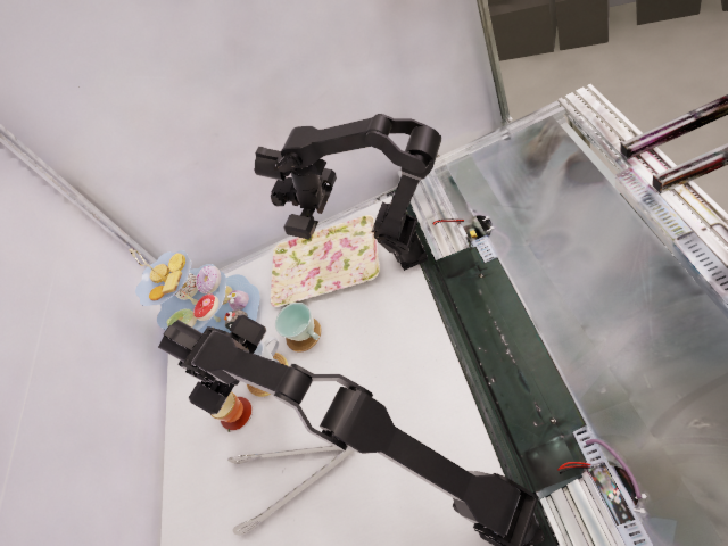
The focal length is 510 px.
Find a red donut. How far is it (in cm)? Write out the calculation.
Position in the image: (199, 312)
Edge pixels: (198, 319), (214, 295)
Span in pixels = sqrt((214 - 198)^2 + (319 - 295)^2) = 29 px
Actual span: about 6.6 cm
Distance from the camera = focal length * actual span / span in pixels = 510 * 6.6 / 29 = 116.1 cm
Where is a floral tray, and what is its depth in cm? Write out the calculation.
Position in the image: (338, 256)
Edge pixels: (272, 275), (377, 245)
Span in pixels = sqrt((377 - 272)^2 + (275 - 245)^2) = 109 px
Actual span: about 29.6 cm
Distance from the camera = focal length * actual span / span in pixels = 510 * 29.6 / 109 = 138.5 cm
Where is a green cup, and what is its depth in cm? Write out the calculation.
Position in the image: (298, 321)
Edge pixels: (287, 304), (300, 341)
Span in pixels = sqrt((300 - 287)^2 + (341 - 304)^2) = 39 px
Actual span: about 9.2 cm
Distance from the camera = focal length * actual span / span in pixels = 510 * 9.2 / 39 = 120.3 cm
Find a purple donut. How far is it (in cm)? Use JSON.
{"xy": [209, 279], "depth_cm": 124.7}
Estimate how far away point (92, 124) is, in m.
1.140
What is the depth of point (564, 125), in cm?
135.0
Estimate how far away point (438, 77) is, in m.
1.242
